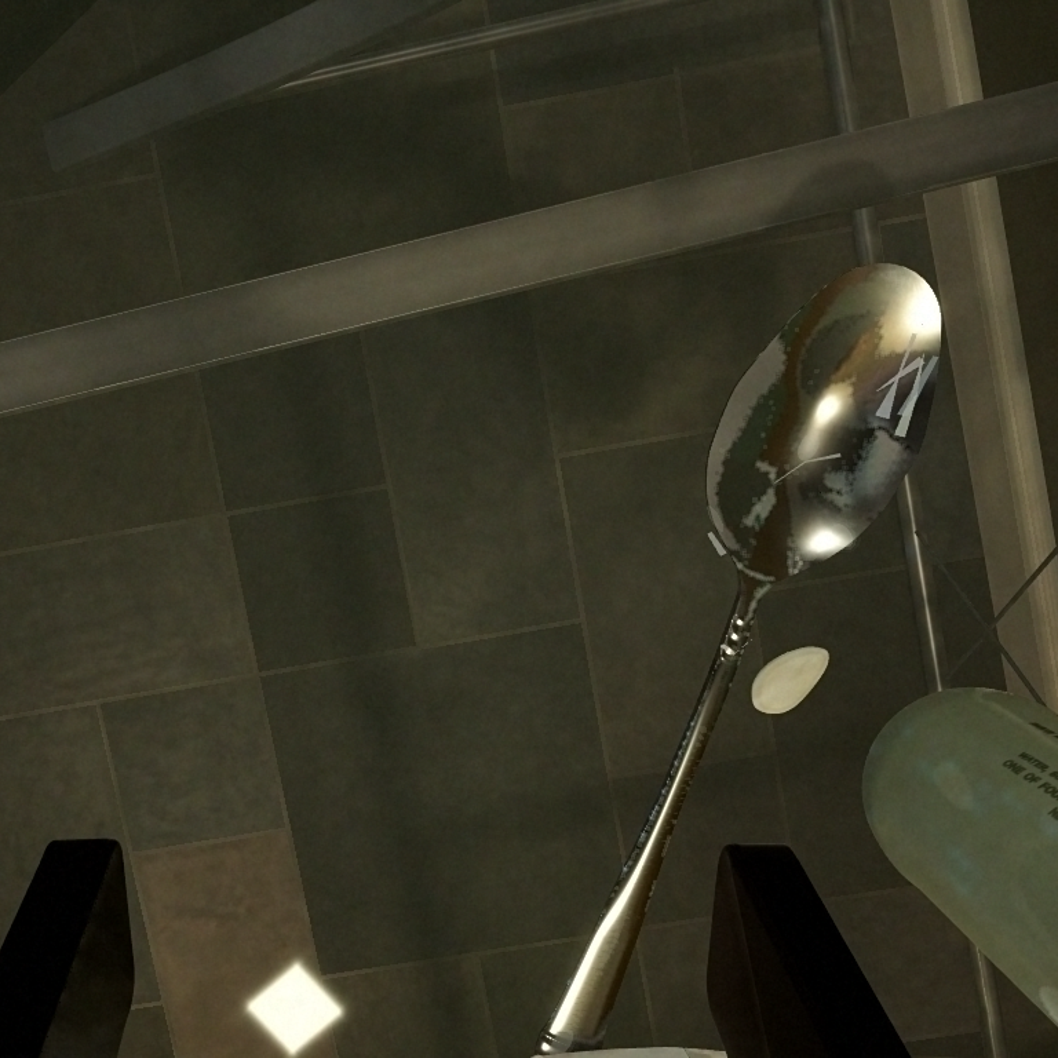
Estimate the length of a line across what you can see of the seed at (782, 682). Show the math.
Real size ≈ 2.0 cm
Endpoints: (757, 709), (818, 647)
Size in the image = √((818 − 757)² + (709 − 647)²) = 87 px
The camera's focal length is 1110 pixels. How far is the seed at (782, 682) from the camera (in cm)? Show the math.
Distance = focal length × real size / size in the image = 1110 × 2.0 / 87 = 25.5 cm
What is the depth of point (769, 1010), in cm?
10.2
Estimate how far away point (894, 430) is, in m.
0.239
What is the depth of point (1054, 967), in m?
0.179
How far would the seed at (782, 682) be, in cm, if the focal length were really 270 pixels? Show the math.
Distance = focal length × real size / size in the image = 270 × 2.0 / 87 = 6.2 cm
